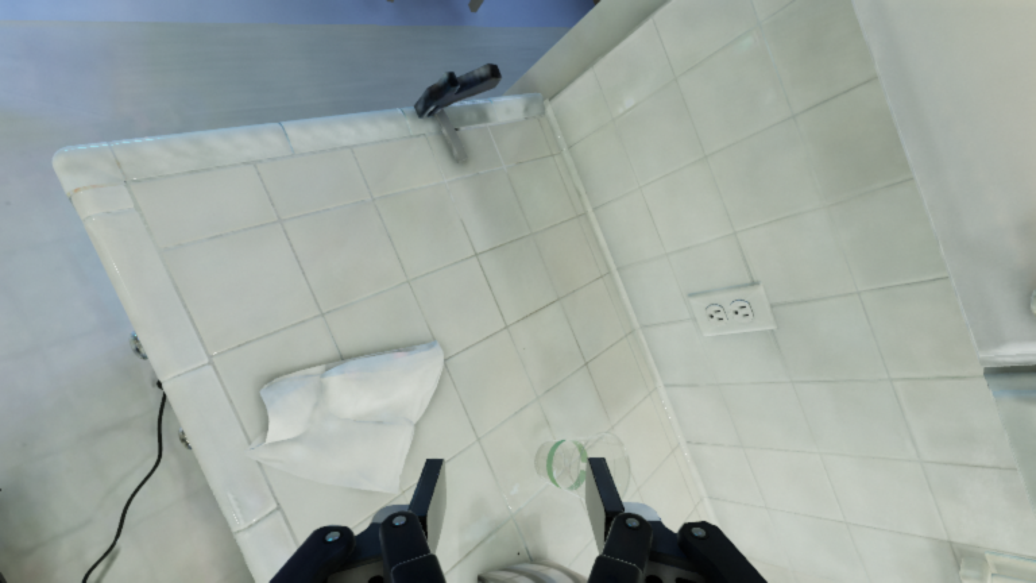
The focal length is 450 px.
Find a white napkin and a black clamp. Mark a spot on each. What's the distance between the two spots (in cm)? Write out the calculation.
White napkin: at (368, 440), depth ≈ 50.4 cm
Black clamp: at (448, 95), depth ≈ 58.4 cm
Offset in the image plane ≈ 42.4 cm
Depth offset = 58.4 - 50.4 = 8.0 cm
Straight-line distance = √(offset in the image plane² + depth offset²) = √(42.4² + 8.0²) = 43.1 cm
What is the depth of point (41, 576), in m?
0.952
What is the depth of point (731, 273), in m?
0.646
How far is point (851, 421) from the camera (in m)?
0.598
